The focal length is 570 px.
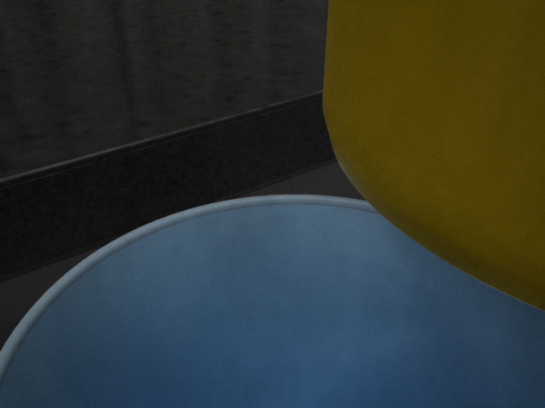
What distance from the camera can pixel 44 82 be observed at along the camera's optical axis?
0.24 m

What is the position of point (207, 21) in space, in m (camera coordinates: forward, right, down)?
(0.320, -0.037, -0.103)

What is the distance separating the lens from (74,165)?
184 mm

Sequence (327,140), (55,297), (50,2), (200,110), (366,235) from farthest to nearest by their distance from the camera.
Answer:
(50,2) → (327,140) → (200,110) → (366,235) → (55,297)

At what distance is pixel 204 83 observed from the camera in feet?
0.79

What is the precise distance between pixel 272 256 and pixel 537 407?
0.05 m

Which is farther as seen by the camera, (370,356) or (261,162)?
(261,162)

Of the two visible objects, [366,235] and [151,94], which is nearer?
[366,235]

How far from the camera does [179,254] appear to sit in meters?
0.10

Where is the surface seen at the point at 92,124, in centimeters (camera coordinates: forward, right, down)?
(20.7, -6.6, -2.9)

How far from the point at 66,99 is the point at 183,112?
50 millimetres

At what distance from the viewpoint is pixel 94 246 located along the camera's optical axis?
225 millimetres

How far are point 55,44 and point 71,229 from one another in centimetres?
13.3

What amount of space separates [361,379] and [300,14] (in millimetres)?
263

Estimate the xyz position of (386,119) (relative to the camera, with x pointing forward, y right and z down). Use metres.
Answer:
(0.042, 0.008, -0.006)

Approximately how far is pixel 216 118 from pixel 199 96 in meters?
0.02

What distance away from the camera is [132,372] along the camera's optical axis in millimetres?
98

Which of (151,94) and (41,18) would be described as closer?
(151,94)

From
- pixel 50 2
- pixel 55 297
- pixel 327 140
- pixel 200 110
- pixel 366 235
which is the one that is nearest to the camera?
pixel 55 297

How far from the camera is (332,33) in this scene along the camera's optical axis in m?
0.05

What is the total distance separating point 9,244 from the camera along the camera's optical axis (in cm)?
18.3

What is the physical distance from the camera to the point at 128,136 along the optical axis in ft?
0.65

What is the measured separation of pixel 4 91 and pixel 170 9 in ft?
0.45
